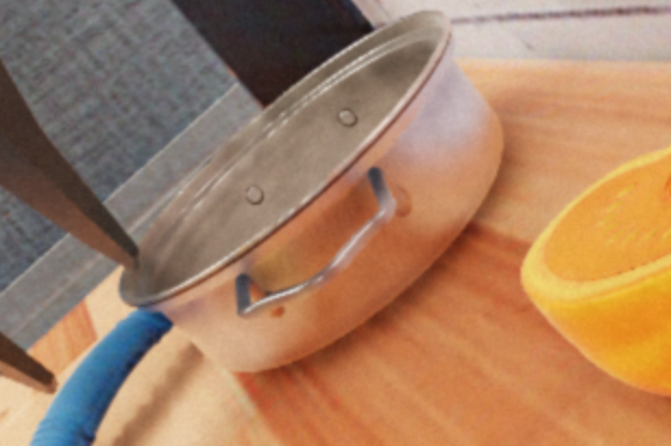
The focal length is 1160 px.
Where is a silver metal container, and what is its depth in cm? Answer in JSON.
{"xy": [384, 170], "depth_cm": 23.2}
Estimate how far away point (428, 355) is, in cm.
21.2
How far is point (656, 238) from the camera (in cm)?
13.2
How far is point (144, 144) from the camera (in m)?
0.483
